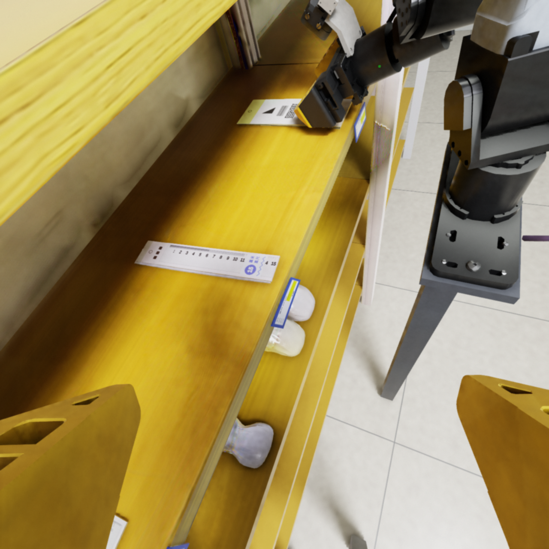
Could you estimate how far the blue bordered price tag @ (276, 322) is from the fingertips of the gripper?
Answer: ~24.9 cm
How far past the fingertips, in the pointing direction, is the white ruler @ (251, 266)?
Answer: ~26.1 cm
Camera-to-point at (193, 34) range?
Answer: ~15.4 cm
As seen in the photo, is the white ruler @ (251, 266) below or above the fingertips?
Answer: above
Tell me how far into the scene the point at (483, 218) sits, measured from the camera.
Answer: ~30.2 cm
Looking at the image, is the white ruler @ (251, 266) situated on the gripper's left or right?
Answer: left
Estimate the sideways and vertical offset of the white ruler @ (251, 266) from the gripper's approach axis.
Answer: left: 3.9 cm, then down: 7.4 cm
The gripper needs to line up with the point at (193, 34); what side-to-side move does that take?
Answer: left: 5.0 cm
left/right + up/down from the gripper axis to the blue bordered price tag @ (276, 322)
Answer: left: 0.8 cm, then down: 12.3 cm
